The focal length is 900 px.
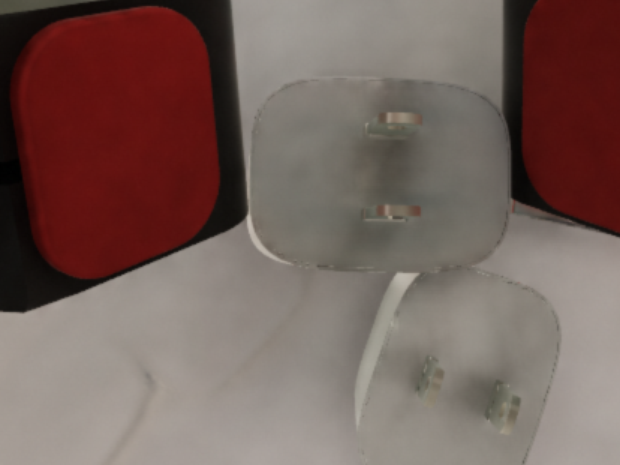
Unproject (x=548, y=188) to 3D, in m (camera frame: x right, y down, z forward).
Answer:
(0.037, -0.007, 0.136)

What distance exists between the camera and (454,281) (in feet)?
0.514

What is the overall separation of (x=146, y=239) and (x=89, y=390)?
0.090 metres

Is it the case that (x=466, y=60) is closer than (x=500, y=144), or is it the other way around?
(x=500, y=144)

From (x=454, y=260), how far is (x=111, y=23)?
0.061 m

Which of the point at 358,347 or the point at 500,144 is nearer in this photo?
the point at 500,144

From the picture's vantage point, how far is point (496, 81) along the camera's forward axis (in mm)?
204

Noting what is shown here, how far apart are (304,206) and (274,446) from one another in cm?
8.5

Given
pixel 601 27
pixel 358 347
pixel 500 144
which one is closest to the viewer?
pixel 601 27

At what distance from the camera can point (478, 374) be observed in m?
0.156

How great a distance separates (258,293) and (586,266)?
0.075m

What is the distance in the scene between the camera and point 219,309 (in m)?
0.205

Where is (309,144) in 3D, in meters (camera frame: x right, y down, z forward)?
(0.000, -0.013, 0.137)

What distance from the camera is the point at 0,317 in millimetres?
207

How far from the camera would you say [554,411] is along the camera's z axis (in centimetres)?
20.2

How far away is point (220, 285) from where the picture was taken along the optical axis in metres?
0.205

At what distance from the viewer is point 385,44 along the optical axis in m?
0.205

